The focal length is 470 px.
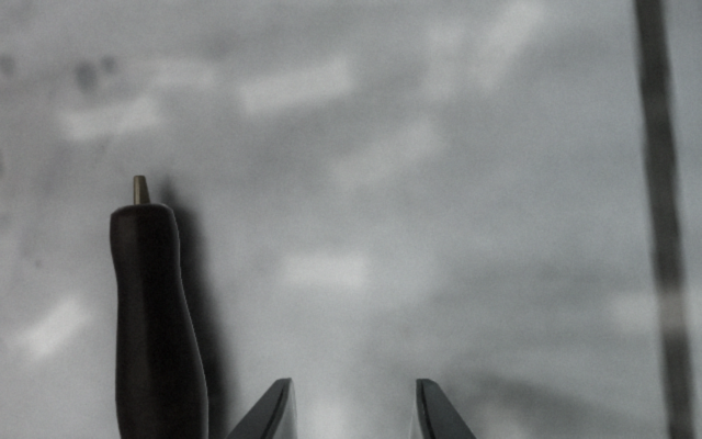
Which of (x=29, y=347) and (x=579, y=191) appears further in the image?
(x=29, y=347)

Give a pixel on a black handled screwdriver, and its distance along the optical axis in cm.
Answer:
(166,344), 12.2 cm

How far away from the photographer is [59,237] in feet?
0.50

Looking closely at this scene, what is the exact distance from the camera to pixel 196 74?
0.13m

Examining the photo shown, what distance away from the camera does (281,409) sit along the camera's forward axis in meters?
0.08

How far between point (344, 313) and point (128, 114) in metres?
0.09

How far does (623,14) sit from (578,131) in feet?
0.09

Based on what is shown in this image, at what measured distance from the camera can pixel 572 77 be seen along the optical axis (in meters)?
0.10

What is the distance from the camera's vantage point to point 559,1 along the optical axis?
0.10 m

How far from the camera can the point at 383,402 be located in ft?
0.41

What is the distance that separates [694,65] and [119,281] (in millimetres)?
144

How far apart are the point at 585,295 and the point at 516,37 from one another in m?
0.06

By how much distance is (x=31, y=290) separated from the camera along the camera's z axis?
157 mm

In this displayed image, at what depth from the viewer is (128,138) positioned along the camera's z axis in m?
0.14

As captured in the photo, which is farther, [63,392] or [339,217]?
[63,392]

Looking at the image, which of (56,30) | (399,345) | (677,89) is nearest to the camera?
(677,89)

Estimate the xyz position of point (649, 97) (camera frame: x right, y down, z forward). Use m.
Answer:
(0.064, -0.026, 0.101)

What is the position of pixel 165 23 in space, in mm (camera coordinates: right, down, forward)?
(-53, -56, 135)
